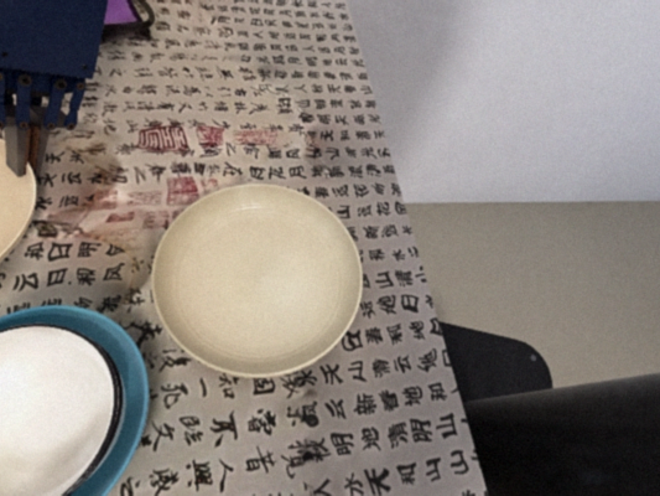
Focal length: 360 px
Operator: Between pixel (39, 422) and pixel (17, 102), which is further from where the shot was taken? Reply in plain English.
Robot: Comparing how far pixel (17, 102) and pixel (39, 422) are from the camera, the farther is pixel (17, 102).
Operator: I need the actual distance from the beige plate at (277, 274) to pixel (17, 102), not the on-screen one. Reply in plain English.
Robot: The beige plate at (277, 274) and pixel (17, 102) are 27.4 centimetres apart.
Operator: What is the depth value of pixel (76, 401)? Reply in plain English.
Robot: The camera is separated from pixel (76, 401) by 26.5 centimetres.
Operator: What distance separates the beige plate at (277, 274) from the camera? Reply in plain English.
Robot: The camera is separated from the beige plate at (277, 274) by 36.0 centimetres.
